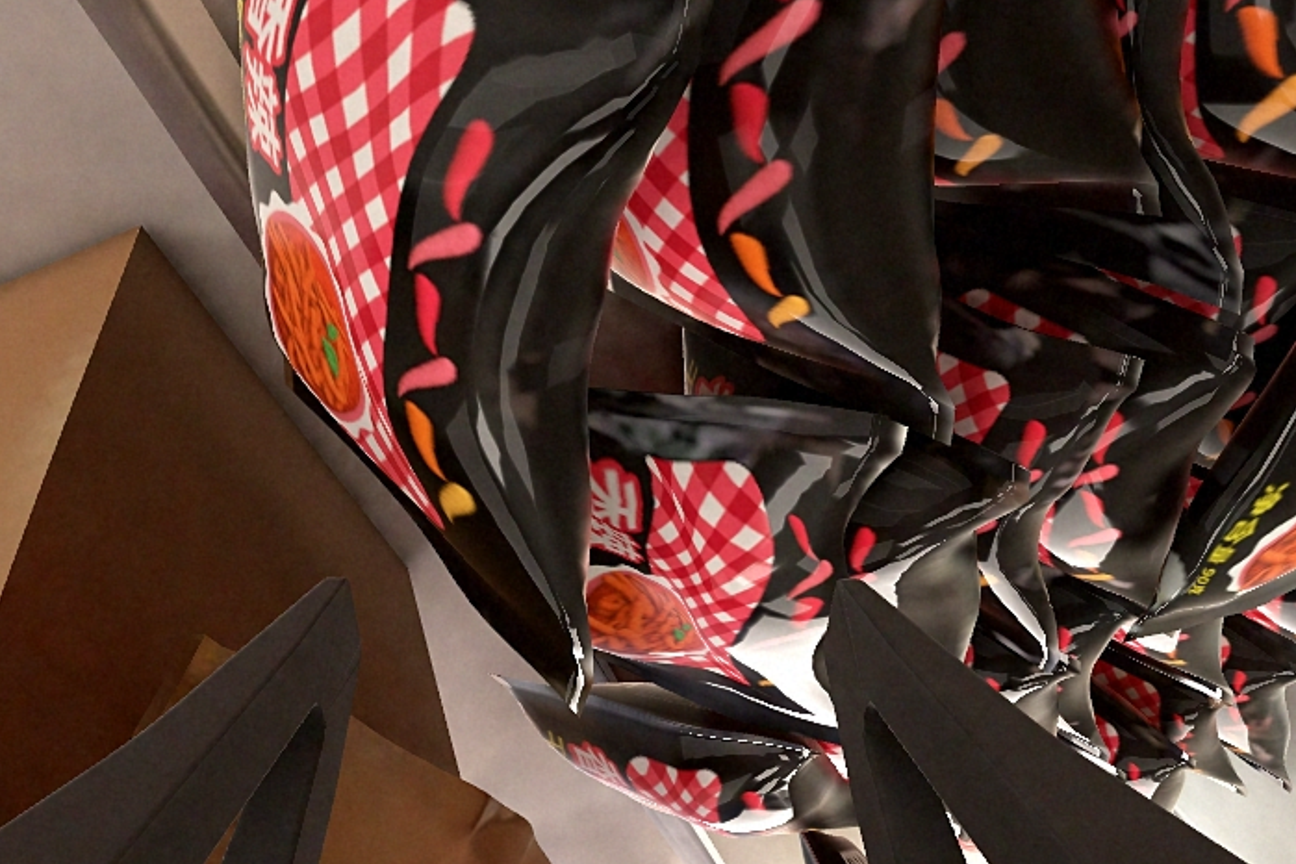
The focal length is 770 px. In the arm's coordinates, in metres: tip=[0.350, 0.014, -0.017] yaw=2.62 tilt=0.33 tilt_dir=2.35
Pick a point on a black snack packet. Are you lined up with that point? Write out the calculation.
Black snack packet: at (393, 21)
Spot straight below the gripper: (498, 381)
Offset right in the image ~ -0.007 m
Offset up in the image ~ 0.059 m
Image right, in the arm's axes = (cos(yaw), sin(yaw)) = (cos(2.62), sin(2.62)) = (-0.867, 0.498)
Image up, in the arm's axes = (-sin(yaw), cos(yaw)) = (-0.498, -0.867)
Move = offset right * image right + offset up * image up = -0.007 * (-0.867, 0.498) + 0.059 * (-0.498, -0.867) = (-0.023, -0.055) m
Target = tip + move = (0.350, 0.014) + (-0.023, -0.055) = (0.327, -0.041) m
Distance to move = sqrt((-0.023)**2 + (-0.055)**2) = 0.060 m
Lined up (within 0.02 m)? 0.060 >= 0.02, so no
